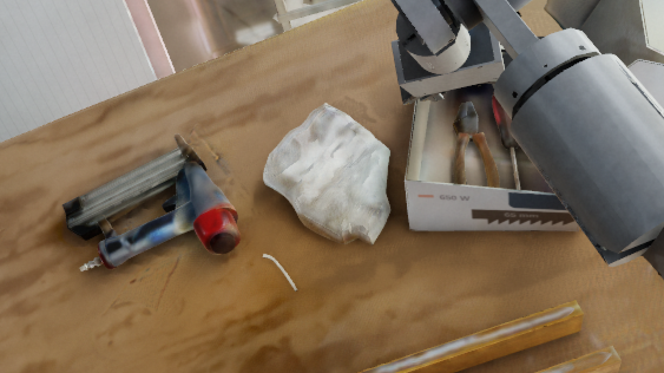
<question>What depth would a depth sensor at the camera report for the point at (x=19, y=60)? Spell it out.</question>
<answer>one thousand five hundred eighty-four millimetres</answer>
<question>From this vantage point, how far off is the point at (x=229, y=234)? Spell it out.</question>
<answer>eight hundred seventy-four millimetres</answer>
<question>Which of the two, the point at (x=99, y=76) or the crumpled white bag seen at (x=344, y=177), is further from the camera?</question>
<answer>the point at (x=99, y=76)</answer>
<question>Tell me which of the point at (x=501, y=69) and the point at (x=632, y=116) sits nearer to the lens.</question>
<answer>the point at (x=632, y=116)</answer>
<question>Tell me if the point at (x=107, y=256) is beyond 370 millimetres from the camera. Write 1 for yes and 0 for no.</question>
<answer>1</answer>
<question>Find the depth of the point at (x=605, y=349). Spell it out.</question>
<answer>six hundred eighty-five millimetres</answer>
<question>How far does the point at (x=229, y=234) sit from the crumpled white bag seen at (x=344, y=177)? Spell it out.</question>
<answer>one hundred seventy-three millimetres</answer>
